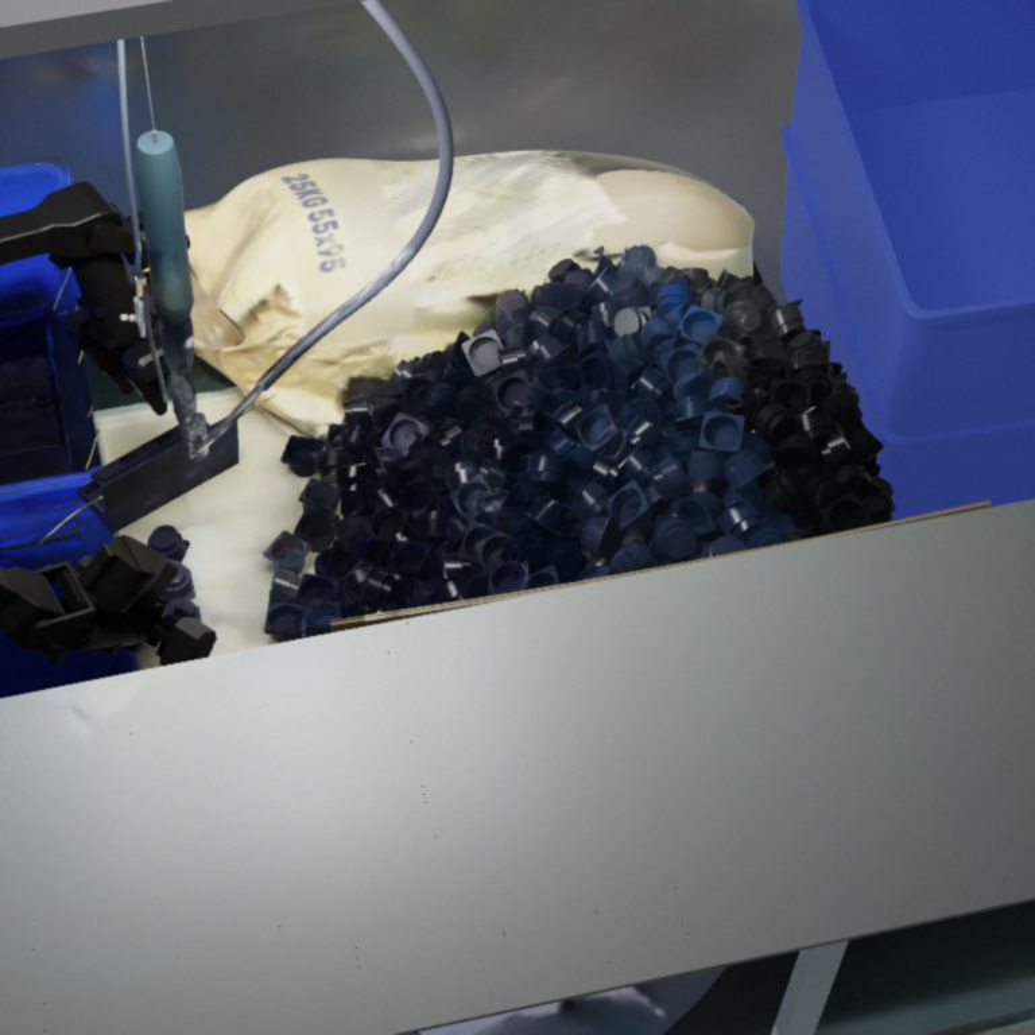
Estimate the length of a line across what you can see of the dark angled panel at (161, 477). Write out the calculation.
Real size ≈ 18.7 cm
Endpoints: (93, 512), (238, 439)
Apparent size = sqrt((238 - 93)^2 + (512 - 439)^2) = 162 px
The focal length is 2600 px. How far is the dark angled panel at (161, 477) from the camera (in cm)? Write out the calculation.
Depth = focal length * real size / apparent size = 2600 * 18.7 / 162 = 300.1 cm
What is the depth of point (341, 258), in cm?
304.6
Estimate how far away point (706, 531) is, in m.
2.724
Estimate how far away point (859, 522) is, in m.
2.728
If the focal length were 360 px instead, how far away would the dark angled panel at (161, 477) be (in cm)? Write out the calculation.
Depth = focal length * real size / apparent size = 360 * 18.7 / 162 = 41.6 cm
